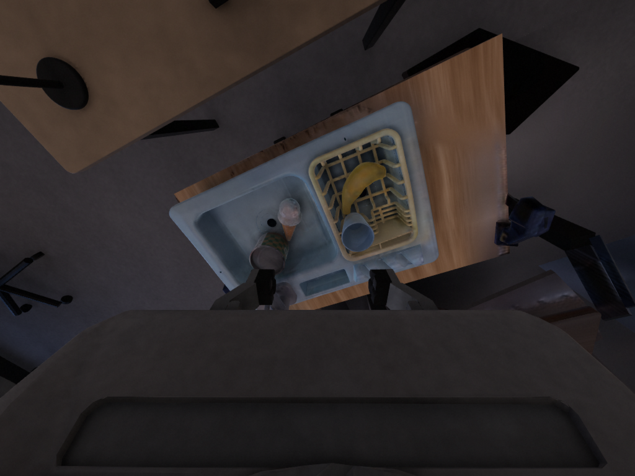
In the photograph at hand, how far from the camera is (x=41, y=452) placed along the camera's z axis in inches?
2.19

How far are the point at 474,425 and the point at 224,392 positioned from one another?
0.07 metres

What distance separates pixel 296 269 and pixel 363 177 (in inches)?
8.24

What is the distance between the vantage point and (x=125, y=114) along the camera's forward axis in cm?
38.8

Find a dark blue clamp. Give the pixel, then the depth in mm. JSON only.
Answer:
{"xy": [526, 223], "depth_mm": 368}

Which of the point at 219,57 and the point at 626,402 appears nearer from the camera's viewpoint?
the point at 626,402

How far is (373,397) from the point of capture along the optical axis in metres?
0.07

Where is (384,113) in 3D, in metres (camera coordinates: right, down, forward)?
(0.087, -0.161, 0.283)

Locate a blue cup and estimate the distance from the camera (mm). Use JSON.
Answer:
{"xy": [354, 235], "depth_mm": 378}

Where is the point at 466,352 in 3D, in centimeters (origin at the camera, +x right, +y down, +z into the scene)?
(5.5, 4.2, 8.1)

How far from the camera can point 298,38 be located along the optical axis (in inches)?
13.11

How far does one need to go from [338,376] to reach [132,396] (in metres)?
0.07

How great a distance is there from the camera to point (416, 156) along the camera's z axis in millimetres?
308

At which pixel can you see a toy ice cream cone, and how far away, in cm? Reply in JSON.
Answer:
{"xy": [286, 216], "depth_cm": 36.9}

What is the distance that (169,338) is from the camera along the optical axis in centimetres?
8.6

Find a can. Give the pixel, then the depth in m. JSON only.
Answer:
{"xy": [276, 242], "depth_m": 0.405}

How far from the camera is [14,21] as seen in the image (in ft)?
1.09

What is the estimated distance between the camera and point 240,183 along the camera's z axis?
1.091 feet

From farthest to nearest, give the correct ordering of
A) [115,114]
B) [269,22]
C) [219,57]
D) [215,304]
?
[115,114]
[219,57]
[269,22]
[215,304]

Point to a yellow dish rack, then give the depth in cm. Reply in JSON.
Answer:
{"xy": [386, 231], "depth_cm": 37.7}

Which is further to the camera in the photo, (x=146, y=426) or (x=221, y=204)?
(x=221, y=204)

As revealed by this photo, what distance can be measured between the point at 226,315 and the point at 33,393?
5.6cm

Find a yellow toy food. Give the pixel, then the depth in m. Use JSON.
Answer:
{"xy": [365, 173], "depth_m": 0.333}
